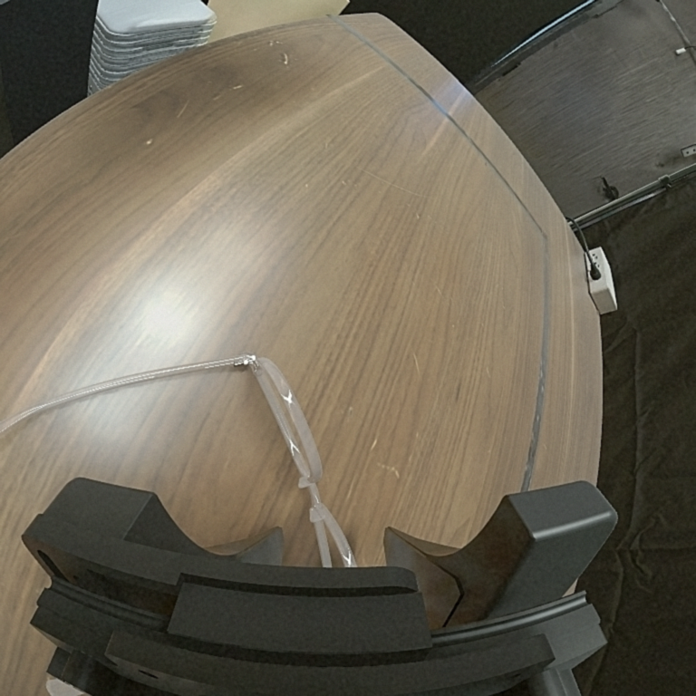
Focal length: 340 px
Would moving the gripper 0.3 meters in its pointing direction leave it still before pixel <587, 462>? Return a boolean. false
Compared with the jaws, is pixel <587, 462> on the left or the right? right
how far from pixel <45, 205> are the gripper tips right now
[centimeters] 21.6 centimeters
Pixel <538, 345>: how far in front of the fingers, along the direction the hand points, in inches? 8.6 inches
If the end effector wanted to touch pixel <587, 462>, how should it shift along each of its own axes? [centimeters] right 36.7 centimeters; down 16.6 centimeters; forward 19.8 centimeters
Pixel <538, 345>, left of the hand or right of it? right
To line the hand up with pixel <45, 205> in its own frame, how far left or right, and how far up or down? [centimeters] left 14.3 centimeters; up 15.9 centimeters
